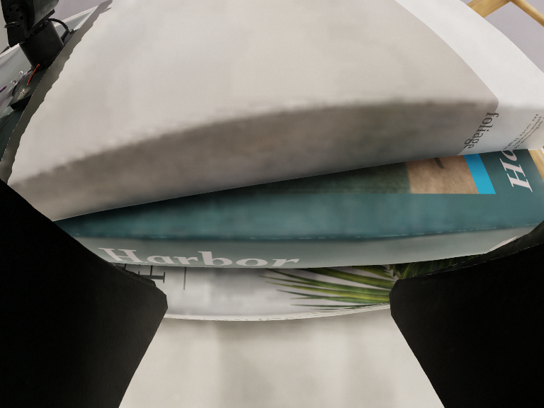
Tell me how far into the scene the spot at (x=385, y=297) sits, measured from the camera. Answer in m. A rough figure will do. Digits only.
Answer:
0.11
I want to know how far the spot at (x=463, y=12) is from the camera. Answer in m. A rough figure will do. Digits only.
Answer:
0.11
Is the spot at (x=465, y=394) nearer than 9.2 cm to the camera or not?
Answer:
Yep.
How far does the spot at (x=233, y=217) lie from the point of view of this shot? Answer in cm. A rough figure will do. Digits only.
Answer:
9
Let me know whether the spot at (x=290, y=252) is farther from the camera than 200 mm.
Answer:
Nope.
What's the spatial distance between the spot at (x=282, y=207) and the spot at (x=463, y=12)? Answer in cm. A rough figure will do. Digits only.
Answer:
18
